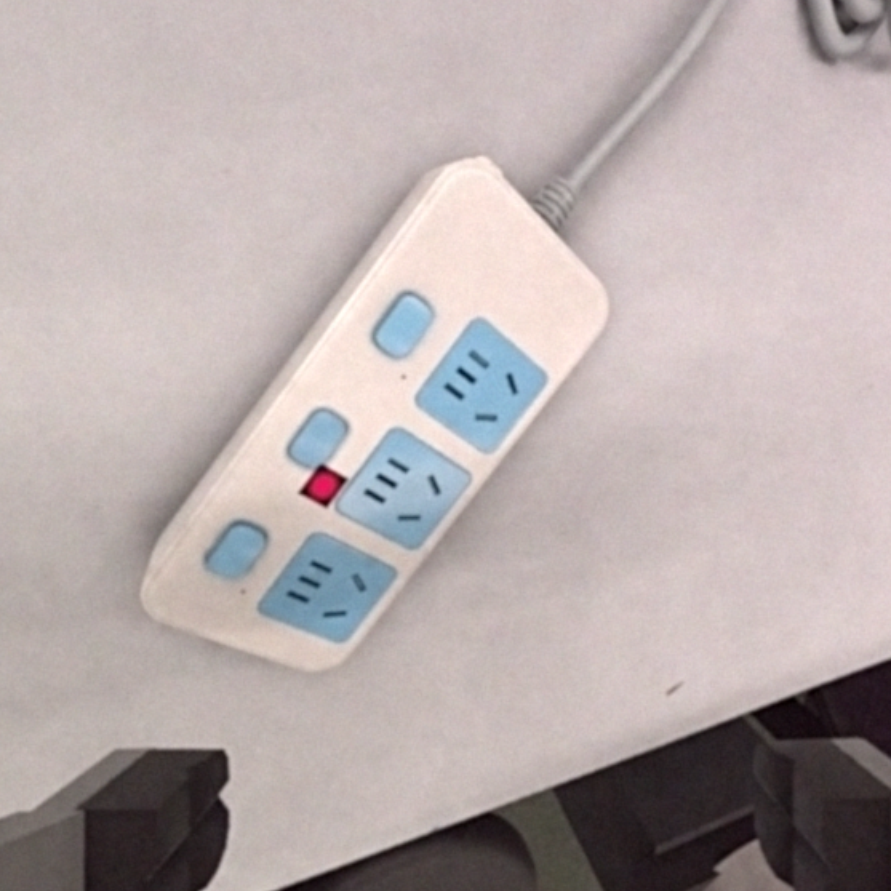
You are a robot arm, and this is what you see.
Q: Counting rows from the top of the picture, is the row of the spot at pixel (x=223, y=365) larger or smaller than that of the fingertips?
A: The row number is smaller for the spot at pixel (x=223, y=365).
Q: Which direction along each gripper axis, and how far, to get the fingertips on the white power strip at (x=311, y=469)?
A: Should be 5.6 cm to the left, 4.7 cm up and 8.6 cm forward.
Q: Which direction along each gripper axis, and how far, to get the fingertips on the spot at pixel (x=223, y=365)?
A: Should be 8.6 cm to the left, 8.0 cm up and 9.3 cm forward.
